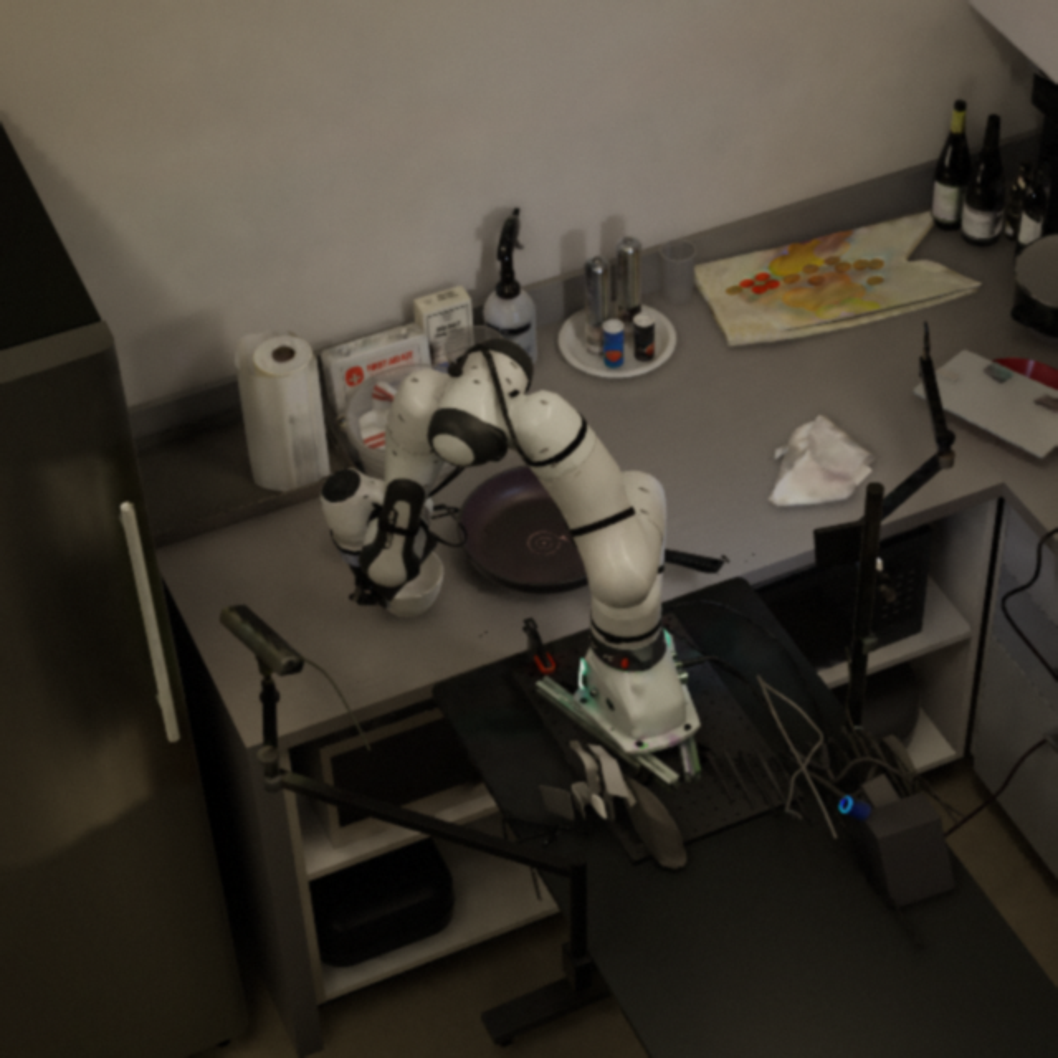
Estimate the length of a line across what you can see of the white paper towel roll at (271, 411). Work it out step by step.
Physical span ≈ 14.4 cm
Edges: (243, 415), (322, 404)
Span in pixels = √((322 − 243)² + (415 − 404)²) = 80 px
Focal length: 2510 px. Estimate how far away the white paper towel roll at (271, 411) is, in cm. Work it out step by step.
Depth = focal length × physical span ÷ span in pixels = 2510 × 14.4 ÷ 80 = 451.8 cm
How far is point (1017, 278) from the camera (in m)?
4.841
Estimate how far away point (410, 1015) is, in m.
4.893
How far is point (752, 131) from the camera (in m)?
4.886
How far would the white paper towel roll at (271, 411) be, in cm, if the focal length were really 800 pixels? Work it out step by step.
Depth = focal length × physical span ÷ span in pixels = 800 × 14.4 ÷ 80 = 144.0 cm
